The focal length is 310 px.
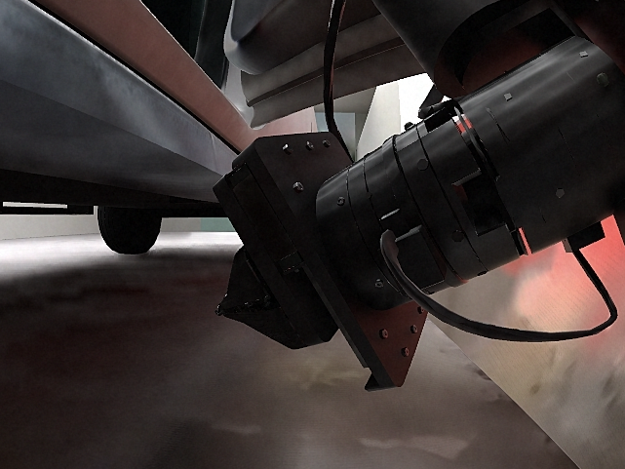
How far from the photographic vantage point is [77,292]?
104.5cm

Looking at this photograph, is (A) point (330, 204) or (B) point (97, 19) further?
(B) point (97, 19)

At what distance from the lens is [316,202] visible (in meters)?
0.109

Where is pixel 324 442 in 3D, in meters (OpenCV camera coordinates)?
(0.018, 0.281, 0.361)

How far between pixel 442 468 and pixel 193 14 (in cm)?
121.5

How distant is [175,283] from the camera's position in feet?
4.521

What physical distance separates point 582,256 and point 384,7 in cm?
11.9

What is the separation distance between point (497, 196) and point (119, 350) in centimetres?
76.3

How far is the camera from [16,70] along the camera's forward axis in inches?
2.78

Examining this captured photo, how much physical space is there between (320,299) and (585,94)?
109 mm

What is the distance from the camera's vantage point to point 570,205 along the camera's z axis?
2.45 inches

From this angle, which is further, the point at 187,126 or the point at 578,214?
the point at 187,126

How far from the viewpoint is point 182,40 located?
777 mm

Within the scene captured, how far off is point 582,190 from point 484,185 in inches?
1.14

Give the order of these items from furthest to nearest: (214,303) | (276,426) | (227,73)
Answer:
1. (214,303)
2. (227,73)
3. (276,426)

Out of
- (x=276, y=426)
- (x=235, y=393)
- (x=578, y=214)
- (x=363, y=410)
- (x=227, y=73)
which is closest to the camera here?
(x=578, y=214)

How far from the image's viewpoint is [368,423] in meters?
0.403

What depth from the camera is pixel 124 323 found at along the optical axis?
2.531 ft

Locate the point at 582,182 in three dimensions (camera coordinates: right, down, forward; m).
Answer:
(0.068, -0.013, 0.058)

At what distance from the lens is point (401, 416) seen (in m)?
0.415

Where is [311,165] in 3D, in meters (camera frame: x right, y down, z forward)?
(0.000, -0.027, 0.119)

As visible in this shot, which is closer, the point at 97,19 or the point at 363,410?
the point at 97,19

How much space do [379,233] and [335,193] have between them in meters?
0.022
